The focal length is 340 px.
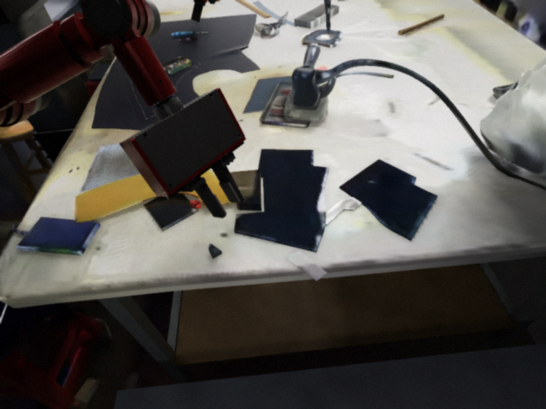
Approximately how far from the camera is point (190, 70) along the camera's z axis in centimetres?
106.7

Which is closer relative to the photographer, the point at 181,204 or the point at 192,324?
the point at 181,204

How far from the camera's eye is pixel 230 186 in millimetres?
499

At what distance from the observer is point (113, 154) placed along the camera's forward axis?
793mm

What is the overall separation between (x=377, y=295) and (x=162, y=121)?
1.041 metres

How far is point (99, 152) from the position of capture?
80.3cm

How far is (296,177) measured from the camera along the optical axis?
0.691m

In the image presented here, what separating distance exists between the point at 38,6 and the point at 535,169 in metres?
1.207

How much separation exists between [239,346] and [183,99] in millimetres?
806

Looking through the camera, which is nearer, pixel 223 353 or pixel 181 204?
pixel 181 204

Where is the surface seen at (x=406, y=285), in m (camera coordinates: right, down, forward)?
(0.490, 0.297, 1.232)

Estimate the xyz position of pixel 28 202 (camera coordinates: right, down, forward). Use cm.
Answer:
(-132.3, -1.0, 181.1)

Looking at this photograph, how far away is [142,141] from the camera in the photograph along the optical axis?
40.4 cm

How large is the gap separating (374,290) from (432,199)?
68.3cm

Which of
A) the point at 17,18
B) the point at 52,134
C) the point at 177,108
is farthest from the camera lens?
the point at 52,134

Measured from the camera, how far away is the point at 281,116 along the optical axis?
0.845 metres

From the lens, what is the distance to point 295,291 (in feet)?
4.082
